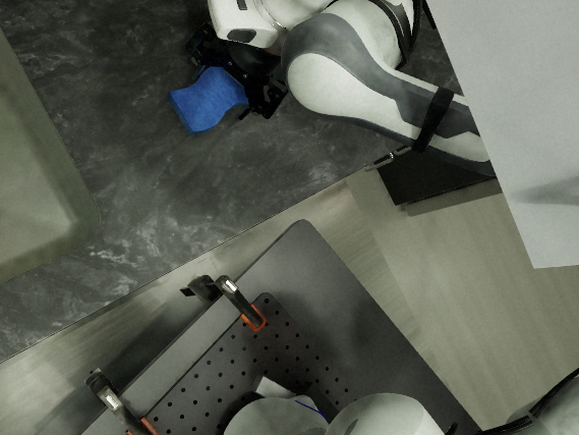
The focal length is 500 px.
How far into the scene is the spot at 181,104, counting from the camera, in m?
0.735

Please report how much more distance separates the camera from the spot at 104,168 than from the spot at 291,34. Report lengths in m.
0.213

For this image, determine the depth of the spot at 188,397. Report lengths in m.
0.711

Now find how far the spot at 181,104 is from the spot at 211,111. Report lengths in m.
0.045

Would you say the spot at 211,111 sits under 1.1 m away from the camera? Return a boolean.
True

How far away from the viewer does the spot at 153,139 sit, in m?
0.730

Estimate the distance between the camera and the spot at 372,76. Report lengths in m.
0.454

